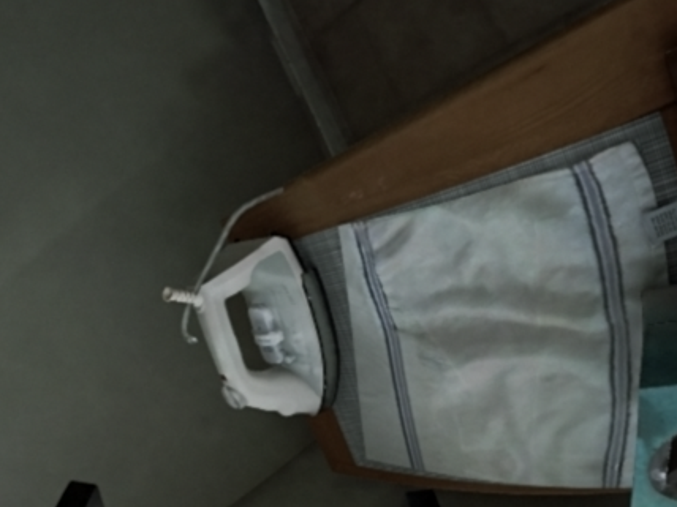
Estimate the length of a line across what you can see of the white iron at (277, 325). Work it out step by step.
Actual span: about 14.5 cm
Endpoints: (215, 364), (327, 296)
Span in pixels = sqrt((327 - 215)^2 + (364 - 296)^2) = 131 px
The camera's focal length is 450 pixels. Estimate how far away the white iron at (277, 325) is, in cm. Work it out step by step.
Depth = focal length * actual span / span in pixels = 450 * 14.5 / 131 = 49.8 cm
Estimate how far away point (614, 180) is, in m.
0.259
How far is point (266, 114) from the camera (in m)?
1.038
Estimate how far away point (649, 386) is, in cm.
15.8
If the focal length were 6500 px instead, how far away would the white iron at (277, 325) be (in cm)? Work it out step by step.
Depth = focal length * actual span / span in pixels = 6500 * 14.5 / 131 = 719.5 cm
